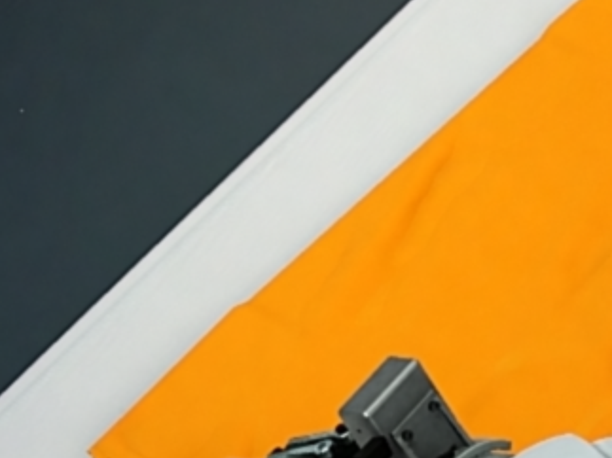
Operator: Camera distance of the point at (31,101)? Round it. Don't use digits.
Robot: Three hundred two centimetres
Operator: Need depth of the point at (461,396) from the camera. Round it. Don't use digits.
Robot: One hundred seventy-one centimetres
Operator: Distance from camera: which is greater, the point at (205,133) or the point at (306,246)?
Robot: The point at (205,133)
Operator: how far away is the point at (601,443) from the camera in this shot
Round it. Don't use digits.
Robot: One hundred forty-three centimetres
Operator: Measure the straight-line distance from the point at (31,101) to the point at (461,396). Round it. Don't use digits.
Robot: One hundred thirty-six centimetres
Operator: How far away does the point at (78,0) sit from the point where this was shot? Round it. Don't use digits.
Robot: Three hundred eleven centimetres
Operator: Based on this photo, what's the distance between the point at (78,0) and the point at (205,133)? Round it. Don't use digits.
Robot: Twenty-three centimetres
